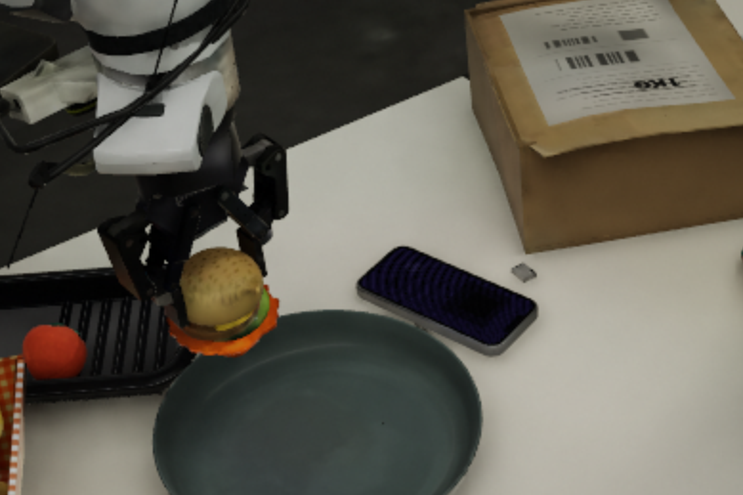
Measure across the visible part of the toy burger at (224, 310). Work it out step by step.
True span ≈ 7.6 cm
Edges: (210, 355), (243, 252)
Apparent span = √((243 - 210)² + (355 - 252)²) = 108 px
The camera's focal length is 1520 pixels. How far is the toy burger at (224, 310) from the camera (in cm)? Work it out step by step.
Depth = focal length × true span / apparent span = 1520 × 7.6 / 108 = 107.0 cm
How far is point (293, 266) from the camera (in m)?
1.35
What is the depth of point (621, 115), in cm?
127.6
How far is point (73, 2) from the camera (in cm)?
90.5
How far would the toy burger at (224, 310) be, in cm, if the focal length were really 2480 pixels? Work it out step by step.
Depth = focal length × true span / apparent span = 2480 × 7.6 / 108 = 174.5 cm
